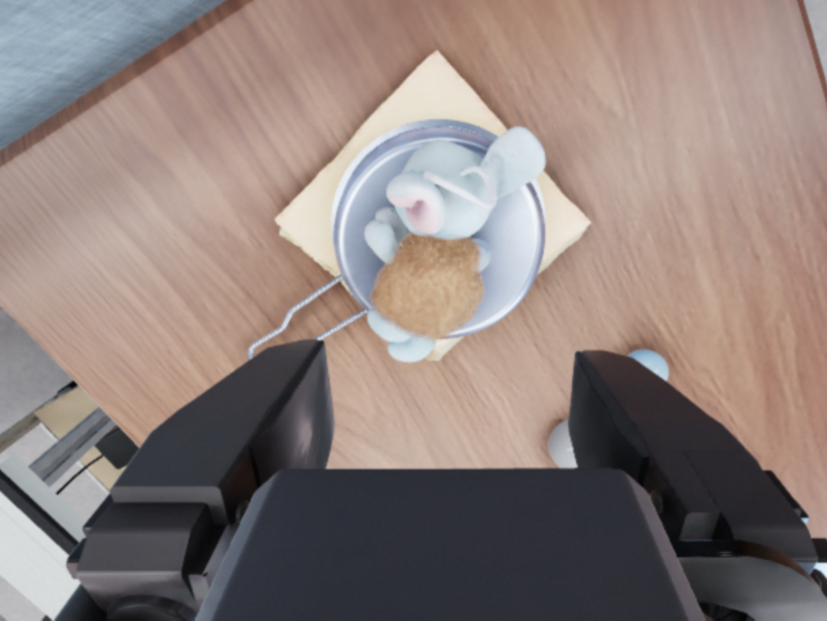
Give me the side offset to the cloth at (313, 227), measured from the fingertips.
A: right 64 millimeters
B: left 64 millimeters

B

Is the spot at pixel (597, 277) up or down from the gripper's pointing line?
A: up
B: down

B

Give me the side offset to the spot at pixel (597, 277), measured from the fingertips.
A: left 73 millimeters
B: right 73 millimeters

B

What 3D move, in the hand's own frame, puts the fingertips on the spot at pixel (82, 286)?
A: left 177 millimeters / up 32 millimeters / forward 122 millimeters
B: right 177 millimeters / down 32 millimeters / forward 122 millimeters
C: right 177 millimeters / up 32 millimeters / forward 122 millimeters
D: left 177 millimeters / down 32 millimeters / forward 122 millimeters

D

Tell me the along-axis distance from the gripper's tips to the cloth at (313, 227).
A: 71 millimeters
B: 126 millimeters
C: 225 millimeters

B

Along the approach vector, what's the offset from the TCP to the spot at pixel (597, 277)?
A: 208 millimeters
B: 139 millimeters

B

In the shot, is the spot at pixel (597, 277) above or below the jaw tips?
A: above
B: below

A

